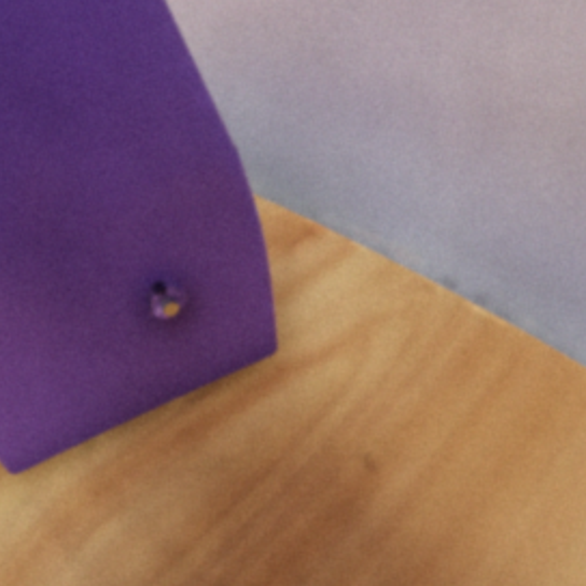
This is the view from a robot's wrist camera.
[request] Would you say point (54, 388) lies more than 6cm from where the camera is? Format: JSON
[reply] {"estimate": true}
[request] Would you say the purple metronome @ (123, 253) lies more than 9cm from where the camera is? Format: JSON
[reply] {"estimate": true}
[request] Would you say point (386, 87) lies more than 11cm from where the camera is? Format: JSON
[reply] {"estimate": true}
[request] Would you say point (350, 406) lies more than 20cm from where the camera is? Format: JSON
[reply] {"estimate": false}
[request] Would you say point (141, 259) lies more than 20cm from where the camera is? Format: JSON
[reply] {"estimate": false}
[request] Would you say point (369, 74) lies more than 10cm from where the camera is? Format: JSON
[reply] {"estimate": true}
